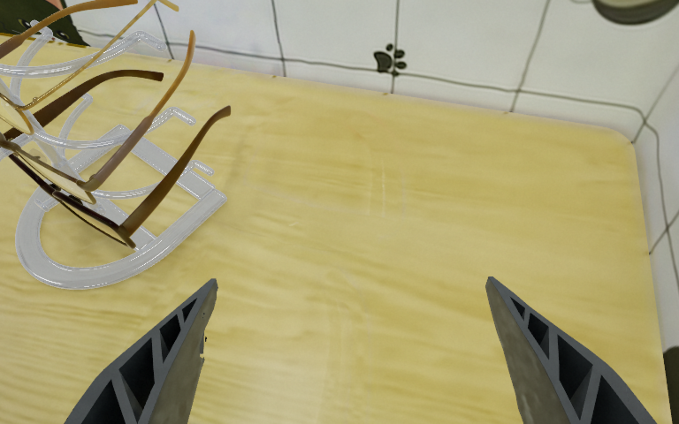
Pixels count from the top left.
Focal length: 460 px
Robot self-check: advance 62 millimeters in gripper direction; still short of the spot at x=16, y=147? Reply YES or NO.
YES

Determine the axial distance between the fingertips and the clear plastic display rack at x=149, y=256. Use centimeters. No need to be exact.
~16 centimeters

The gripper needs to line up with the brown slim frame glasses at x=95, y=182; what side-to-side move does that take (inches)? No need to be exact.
left: 6 inches

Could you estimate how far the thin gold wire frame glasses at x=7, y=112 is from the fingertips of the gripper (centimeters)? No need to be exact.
~21 centimeters

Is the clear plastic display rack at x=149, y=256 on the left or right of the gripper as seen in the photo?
left

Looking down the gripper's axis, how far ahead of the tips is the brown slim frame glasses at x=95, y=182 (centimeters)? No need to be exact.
~13 centimeters

